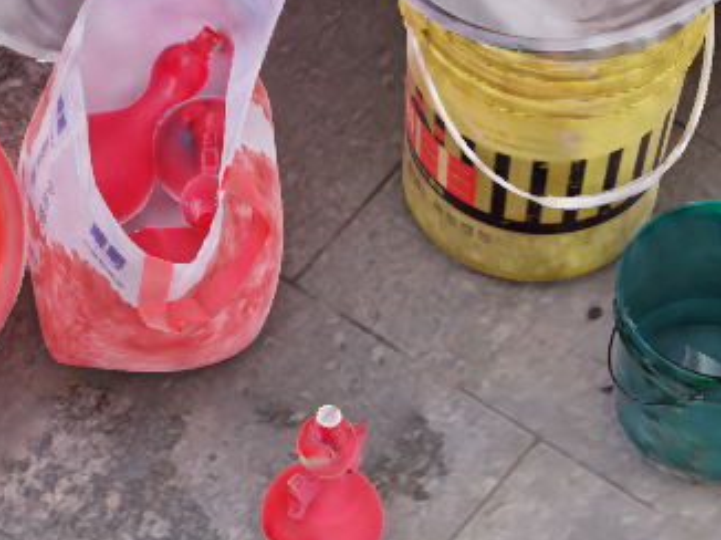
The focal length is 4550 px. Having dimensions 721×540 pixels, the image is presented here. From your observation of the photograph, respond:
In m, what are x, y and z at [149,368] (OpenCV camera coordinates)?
(-0.207, 0.096, 4.449)

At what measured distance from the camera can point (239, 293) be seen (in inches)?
173.68

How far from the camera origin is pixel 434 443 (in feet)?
14.580

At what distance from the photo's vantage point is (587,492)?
441.9 centimetres

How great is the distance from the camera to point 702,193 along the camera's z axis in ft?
15.183

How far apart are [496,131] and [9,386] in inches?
21.45

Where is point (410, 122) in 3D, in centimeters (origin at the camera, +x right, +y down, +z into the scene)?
(4.9, -14.6, 450.6)

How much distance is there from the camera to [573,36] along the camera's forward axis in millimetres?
4296

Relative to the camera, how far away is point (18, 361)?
14.695 ft

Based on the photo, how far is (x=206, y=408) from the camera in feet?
14.622

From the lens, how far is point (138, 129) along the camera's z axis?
14.760 feet

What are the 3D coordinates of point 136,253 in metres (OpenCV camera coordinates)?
(-0.208, -0.015, 4.223)

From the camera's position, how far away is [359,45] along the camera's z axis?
471.8 centimetres
